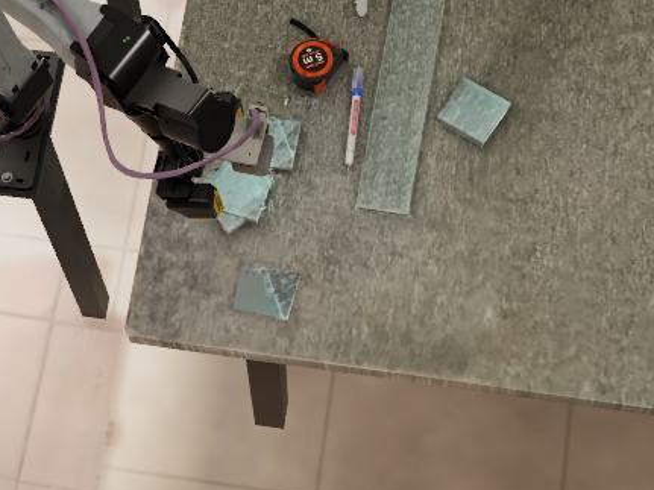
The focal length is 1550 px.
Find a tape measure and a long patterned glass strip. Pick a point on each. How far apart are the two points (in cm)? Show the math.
Tape measure: pixel (307, 53), depth ≈ 200.0 cm
Long patterned glass strip: pixel (393, 152), depth ≈ 197.6 cm
Difference in the image plane ≈ 16.9 cm
Depth difference = 200.0 - 197.6 = 2.4 cm
Distance = √(difference in the image plane² + depth difference²) = √(16.9² + 2.4²) = 17.1 cm
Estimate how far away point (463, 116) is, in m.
1.973
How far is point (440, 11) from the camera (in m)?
2.031
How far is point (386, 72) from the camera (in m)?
2.013
